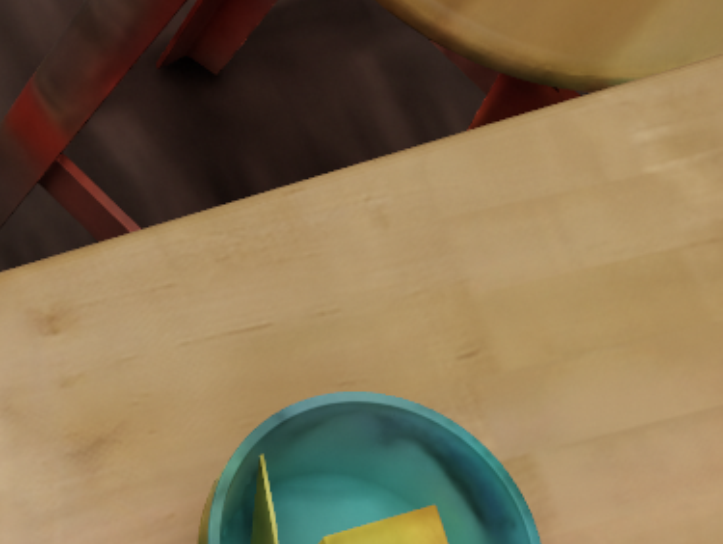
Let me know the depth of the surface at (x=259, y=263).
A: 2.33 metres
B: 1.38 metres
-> B
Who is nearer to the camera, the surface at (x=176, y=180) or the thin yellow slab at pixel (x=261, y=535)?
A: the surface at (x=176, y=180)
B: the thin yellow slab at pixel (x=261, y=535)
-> B
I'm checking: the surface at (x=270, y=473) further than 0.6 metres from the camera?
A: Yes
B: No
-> A
